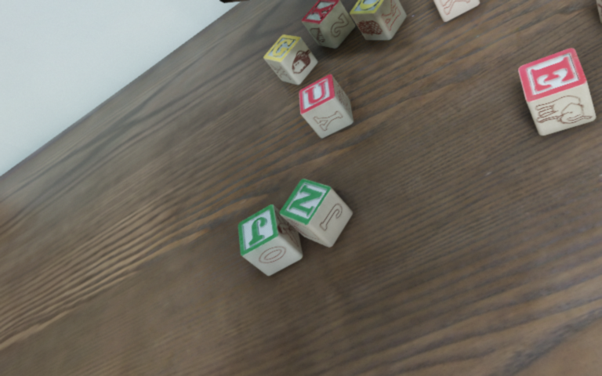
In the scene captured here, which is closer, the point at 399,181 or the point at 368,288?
the point at 368,288

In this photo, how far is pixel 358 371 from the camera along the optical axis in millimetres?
276

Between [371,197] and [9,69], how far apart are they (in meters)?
0.559

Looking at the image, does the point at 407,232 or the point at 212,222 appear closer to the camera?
the point at 407,232

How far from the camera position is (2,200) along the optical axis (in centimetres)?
71.6

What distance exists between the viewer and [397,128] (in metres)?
0.366

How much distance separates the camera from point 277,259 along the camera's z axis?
34.0cm

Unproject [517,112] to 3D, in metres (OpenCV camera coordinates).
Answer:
(0.133, -0.046, 0.315)

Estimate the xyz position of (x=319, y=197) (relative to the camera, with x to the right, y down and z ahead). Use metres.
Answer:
(0.012, 0.006, 0.324)

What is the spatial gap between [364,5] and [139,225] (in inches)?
11.08

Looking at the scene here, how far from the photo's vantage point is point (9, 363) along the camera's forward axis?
47.0cm

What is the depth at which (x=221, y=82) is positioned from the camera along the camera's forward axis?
1.822 ft

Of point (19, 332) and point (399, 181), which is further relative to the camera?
point (19, 332)

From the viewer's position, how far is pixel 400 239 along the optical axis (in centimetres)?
31.0

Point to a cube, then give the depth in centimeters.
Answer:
[377, 22], 41.8 centimeters

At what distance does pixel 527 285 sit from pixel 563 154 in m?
0.080

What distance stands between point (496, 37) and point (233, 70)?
0.287 m

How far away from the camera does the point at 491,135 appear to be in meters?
0.316
